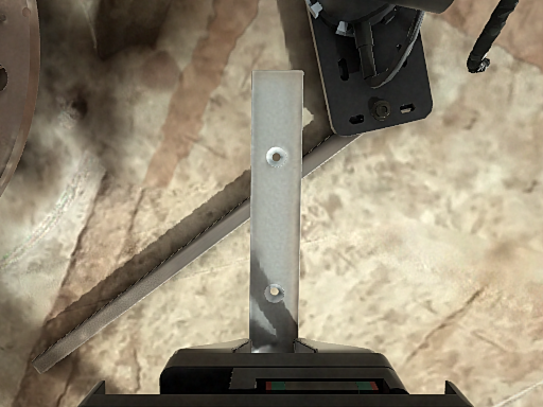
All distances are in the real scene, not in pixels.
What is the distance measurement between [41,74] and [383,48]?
256 mm

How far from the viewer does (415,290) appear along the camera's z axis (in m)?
0.31

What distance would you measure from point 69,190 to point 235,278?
15.0 centimetres

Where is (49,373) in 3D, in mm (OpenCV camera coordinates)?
(-186, 143, 332)

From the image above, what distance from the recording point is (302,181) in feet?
1.00

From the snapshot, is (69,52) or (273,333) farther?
(69,52)

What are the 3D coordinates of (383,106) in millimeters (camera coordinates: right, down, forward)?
(76, -66, 270)

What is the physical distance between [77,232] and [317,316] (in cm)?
20.3

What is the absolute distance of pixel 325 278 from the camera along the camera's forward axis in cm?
31.3

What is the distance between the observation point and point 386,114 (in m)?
0.27

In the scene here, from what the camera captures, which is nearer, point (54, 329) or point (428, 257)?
point (428, 257)

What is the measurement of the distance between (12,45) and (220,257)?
0.631ft

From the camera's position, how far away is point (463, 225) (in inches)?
11.94

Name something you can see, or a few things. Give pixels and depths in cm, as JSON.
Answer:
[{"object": "long metal bar", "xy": [81, 336], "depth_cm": 31.3}]

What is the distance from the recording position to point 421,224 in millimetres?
305

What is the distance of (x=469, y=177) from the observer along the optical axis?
299 mm

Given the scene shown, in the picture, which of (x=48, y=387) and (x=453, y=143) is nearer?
(x=453, y=143)

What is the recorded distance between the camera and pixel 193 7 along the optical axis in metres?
0.30
